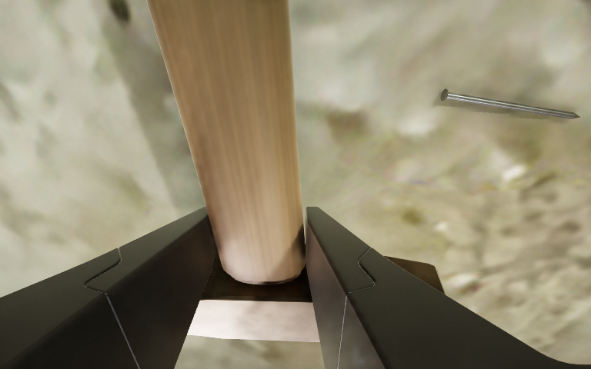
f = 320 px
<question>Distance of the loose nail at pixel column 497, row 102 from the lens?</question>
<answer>About 11.2 cm.</answer>
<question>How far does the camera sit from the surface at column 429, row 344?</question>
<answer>About 4.0 cm.</answer>
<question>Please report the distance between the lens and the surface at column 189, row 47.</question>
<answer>About 6.1 cm.</answer>
